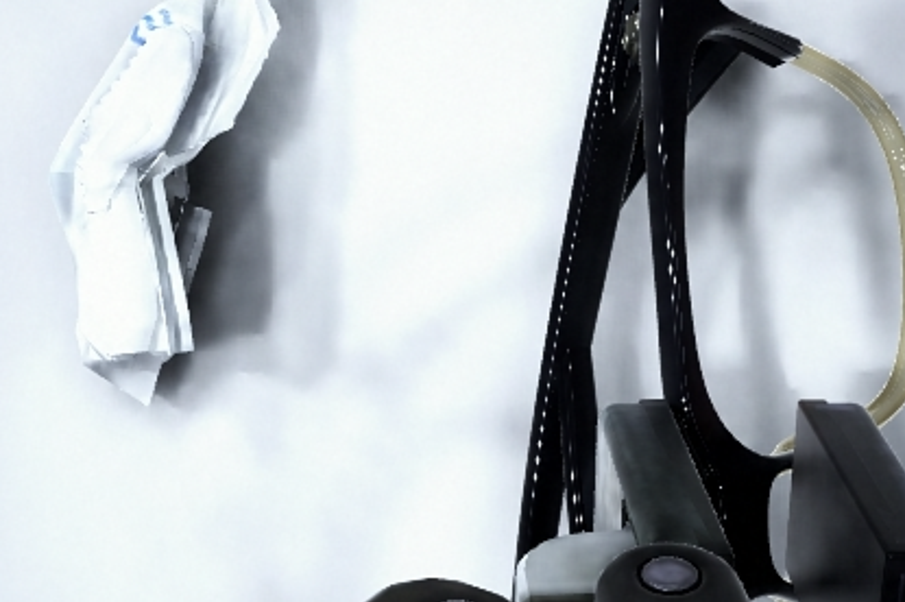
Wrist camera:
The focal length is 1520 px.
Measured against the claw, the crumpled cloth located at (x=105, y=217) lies left.
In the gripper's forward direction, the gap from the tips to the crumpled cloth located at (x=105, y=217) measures 7.5 cm.
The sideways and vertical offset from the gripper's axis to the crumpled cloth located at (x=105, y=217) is 8.4 cm to the left and 1.0 cm up.
